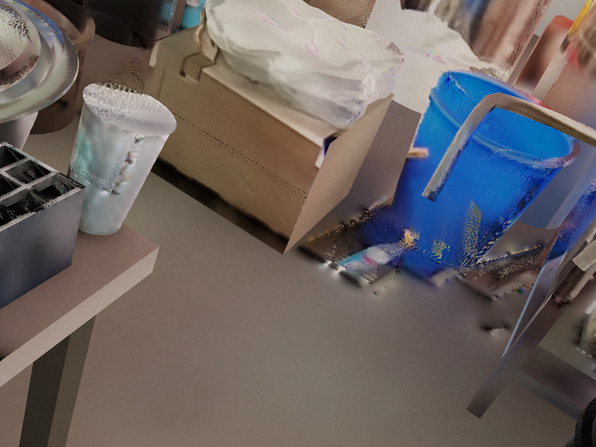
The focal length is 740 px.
**How far does the camera sit from the spot at (53,204) (centimeters)? Leave out the unit.**
58.9

**Has the spot at (26,73) got more than 140 cm of space between it and the camera? Write 1 for yes and 0 for no.**
0

**Could you estimate how far the spot at (91,95) is from the camera (centimeters)? Leave out the unit.**
65.3

**Estimate the distance from the camera to the spot at (8,39). I need it in centimeters. Leave out the unit.**
69.7

**What's the depth to the spot at (142,140) (centimeters)? Leave out the unit.**
64.3

**Estimate depth: the spot at (64,250). I need it in centimeters. Leave out the unit.**
64.2

**If I'm looking through this camera, how far away is the spot at (6,139) (centimeters)? Leave out the unit.**
68.6

